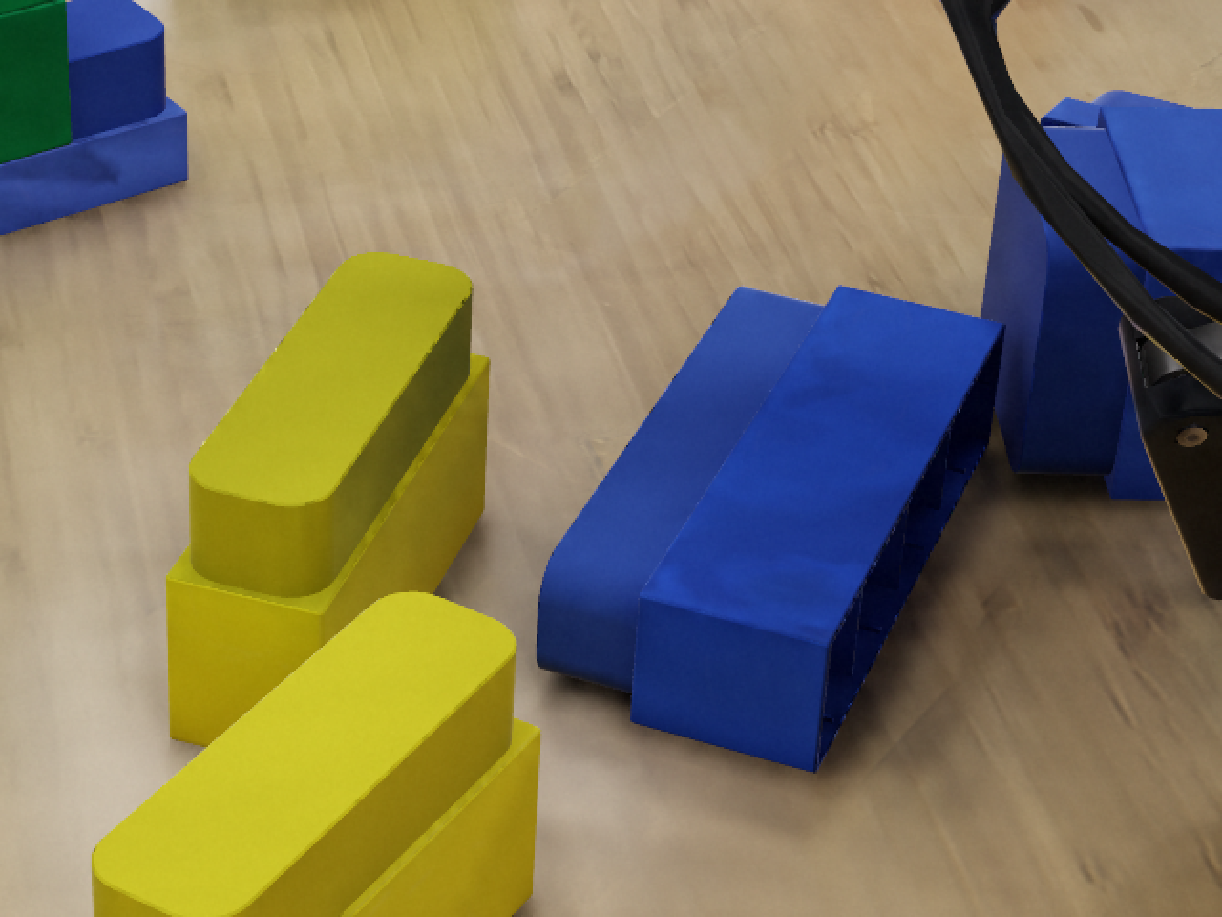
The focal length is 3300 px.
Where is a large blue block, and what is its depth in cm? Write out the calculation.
Position in the image: (818, 421)
Opposite edges: (637, 428), (920, 576)
Size in pixels = sqrt((920 - 637)^2 + (576 - 428)^2) = 319 px
True size: about 6.7 cm
Distance from the camera = focal length * true size / size in pixels = 3300 * 6.7 / 319 = 69.3 cm
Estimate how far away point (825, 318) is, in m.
0.706
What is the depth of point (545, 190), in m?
0.811
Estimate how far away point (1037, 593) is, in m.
0.680
